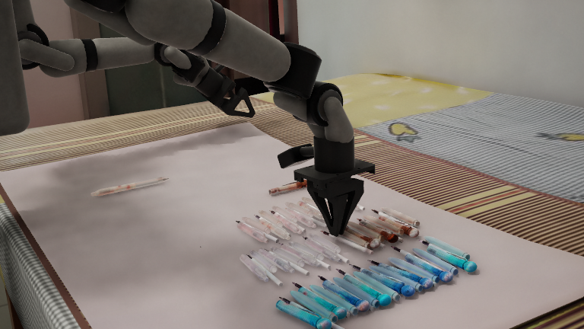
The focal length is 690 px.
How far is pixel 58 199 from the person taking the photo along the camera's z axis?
1240mm

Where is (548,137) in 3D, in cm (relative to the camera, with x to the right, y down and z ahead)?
(54.5, -5.7, 146.7)

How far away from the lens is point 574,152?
1353mm

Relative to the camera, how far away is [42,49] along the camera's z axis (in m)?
1.256

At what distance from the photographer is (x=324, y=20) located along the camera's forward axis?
2406 mm

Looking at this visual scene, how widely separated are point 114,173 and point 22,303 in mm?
377

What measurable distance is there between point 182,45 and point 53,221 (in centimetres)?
52.2

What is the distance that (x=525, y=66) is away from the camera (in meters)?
1.740

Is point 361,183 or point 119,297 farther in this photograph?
point 361,183

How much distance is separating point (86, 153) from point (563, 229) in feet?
3.223

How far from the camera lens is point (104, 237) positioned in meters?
1.055

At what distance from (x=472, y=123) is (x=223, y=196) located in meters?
0.670

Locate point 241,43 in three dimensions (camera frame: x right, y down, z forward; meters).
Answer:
(-0.057, -0.137, 0.785)

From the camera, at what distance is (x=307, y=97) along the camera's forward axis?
0.887 metres

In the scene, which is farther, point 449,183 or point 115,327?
point 449,183

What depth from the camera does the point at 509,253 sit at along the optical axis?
3.080ft

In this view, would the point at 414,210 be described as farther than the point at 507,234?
Yes
